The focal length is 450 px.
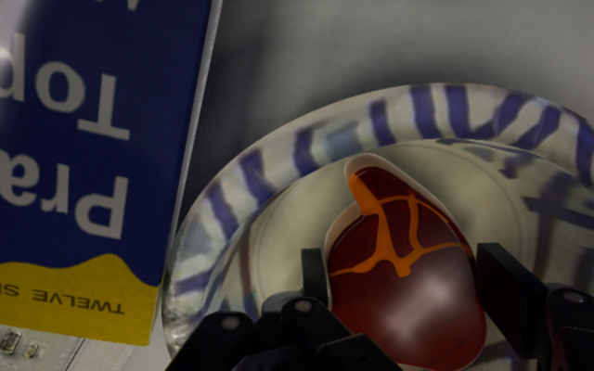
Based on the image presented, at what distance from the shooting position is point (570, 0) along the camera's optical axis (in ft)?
0.449

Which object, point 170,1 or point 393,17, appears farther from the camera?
point 393,17

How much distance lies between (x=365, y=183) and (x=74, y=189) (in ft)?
0.263

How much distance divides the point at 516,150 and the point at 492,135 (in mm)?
20

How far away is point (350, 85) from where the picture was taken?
0.482ft

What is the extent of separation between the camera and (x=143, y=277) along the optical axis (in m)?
0.126

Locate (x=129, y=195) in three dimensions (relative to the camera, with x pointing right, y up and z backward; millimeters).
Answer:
(-42, -2, -115)

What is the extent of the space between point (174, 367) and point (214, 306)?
0.170 ft

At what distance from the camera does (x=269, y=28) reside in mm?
139

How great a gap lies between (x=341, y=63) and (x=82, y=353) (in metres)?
0.160

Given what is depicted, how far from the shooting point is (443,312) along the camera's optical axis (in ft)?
0.525

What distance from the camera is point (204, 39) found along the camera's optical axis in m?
0.099

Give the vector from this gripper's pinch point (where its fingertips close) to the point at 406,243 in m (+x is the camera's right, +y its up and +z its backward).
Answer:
(-0.001, 0.010, 0.019)

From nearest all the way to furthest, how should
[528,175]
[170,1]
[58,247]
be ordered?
[170,1] < [58,247] < [528,175]

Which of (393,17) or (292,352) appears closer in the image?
(292,352)

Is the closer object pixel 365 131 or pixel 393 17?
pixel 365 131

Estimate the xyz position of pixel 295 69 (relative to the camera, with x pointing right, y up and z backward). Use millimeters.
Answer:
(0, 37, -144)

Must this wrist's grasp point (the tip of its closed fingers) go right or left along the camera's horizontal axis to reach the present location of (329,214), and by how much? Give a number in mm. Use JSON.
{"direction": "left", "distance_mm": 24}

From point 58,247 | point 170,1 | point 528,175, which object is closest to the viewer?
point 170,1

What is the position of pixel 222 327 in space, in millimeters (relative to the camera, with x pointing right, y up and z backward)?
(-18, -34, -108)

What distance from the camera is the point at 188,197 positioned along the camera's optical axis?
0.163 meters

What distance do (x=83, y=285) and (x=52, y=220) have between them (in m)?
0.021

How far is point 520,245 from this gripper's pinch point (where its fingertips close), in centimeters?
4.7

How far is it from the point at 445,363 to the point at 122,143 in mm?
140

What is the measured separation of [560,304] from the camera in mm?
112

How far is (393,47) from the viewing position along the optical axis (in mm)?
142
